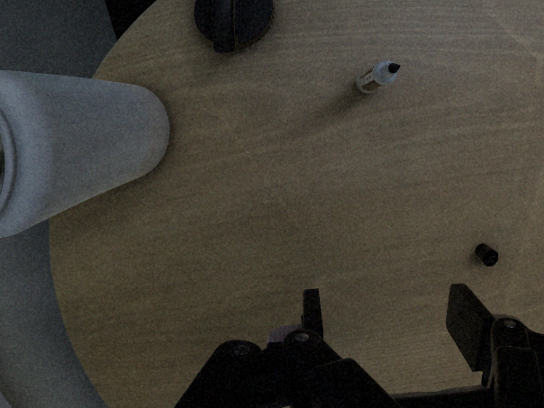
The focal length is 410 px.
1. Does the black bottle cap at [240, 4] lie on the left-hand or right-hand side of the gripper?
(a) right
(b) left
b
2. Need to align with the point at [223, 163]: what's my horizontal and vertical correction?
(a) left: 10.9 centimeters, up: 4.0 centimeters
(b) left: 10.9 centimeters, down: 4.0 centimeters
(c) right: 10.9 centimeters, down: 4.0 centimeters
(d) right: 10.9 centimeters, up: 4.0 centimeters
a
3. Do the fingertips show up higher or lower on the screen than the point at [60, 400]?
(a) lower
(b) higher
b
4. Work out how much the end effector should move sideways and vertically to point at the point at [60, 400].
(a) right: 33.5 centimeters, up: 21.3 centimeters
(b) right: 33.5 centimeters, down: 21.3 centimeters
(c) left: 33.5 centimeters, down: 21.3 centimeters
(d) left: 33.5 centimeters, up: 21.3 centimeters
c
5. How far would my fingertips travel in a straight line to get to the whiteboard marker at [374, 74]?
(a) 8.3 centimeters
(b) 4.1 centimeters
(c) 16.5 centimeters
c
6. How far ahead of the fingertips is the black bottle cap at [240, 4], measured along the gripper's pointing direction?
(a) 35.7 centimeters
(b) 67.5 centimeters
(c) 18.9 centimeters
c
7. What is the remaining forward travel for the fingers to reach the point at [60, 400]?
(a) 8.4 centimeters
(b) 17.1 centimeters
b
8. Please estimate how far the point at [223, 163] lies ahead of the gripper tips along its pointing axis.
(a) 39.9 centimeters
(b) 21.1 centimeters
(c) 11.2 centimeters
b
